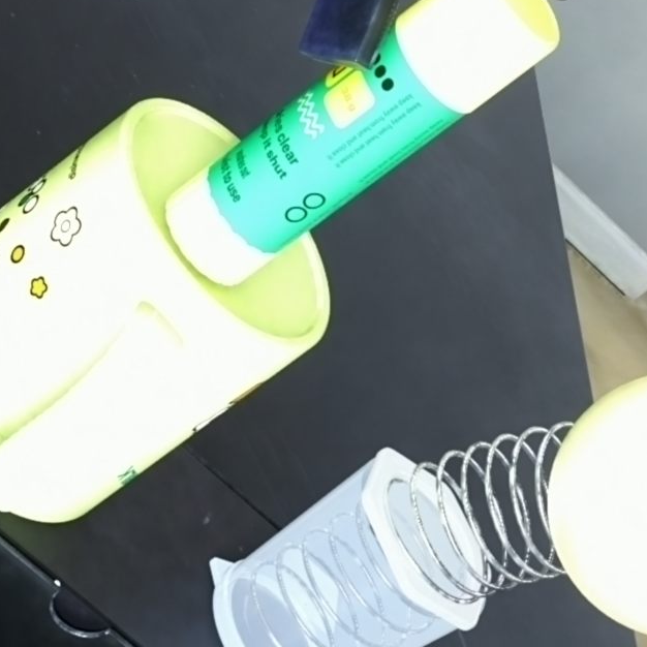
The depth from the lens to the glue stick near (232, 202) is twenty-five inches.
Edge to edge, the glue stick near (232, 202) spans one inch.
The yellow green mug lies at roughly twenty-six inches from the camera.
